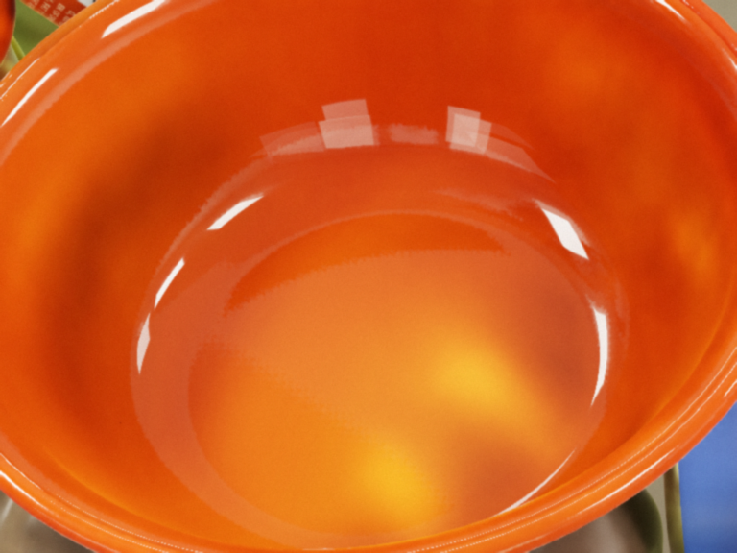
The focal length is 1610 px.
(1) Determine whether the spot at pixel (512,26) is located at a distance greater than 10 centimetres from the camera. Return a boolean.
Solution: True
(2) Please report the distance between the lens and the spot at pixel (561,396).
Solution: Around 31.4 centimetres
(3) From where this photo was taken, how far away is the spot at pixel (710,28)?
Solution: Around 29.9 centimetres
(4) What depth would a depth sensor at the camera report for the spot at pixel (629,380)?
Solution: Around 31.1 centimetres
